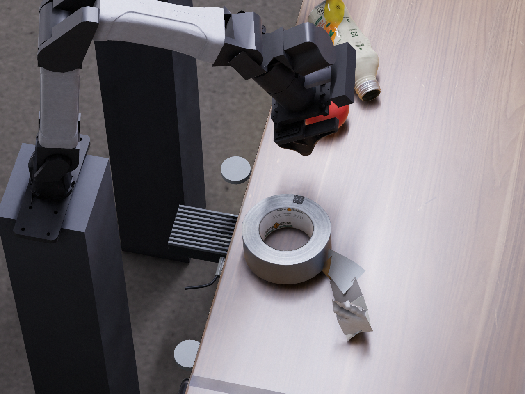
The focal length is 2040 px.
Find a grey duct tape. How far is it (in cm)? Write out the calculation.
Pixel: (345, 288)
Edges: (248, 211), (362, 294)
Size in the image = sqrt((362 - 248)^2 + (294 - 211)^2) = 141 px
Real size ≈ 21.4 cm
Distance = focal length * real size / size in the image = 2040 * 21.4 / 141 = 309.6 cm
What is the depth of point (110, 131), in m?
3.758
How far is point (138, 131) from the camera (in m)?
3.738
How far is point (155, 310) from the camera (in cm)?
402.3
